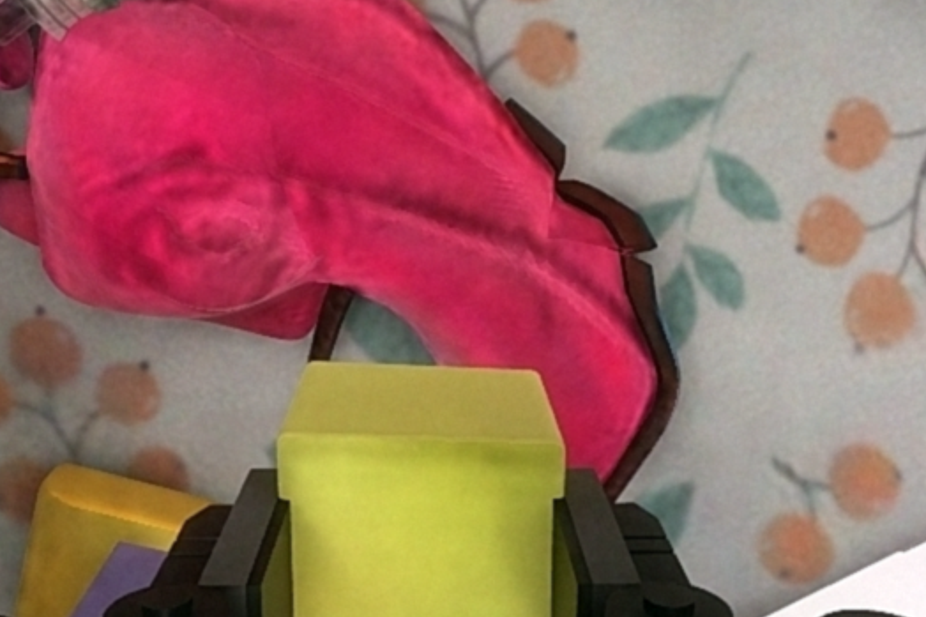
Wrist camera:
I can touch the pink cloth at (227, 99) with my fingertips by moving 0.05 metres to the left, 0.05 metres up and 0.16 metres forward.
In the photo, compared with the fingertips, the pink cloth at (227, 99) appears higher.
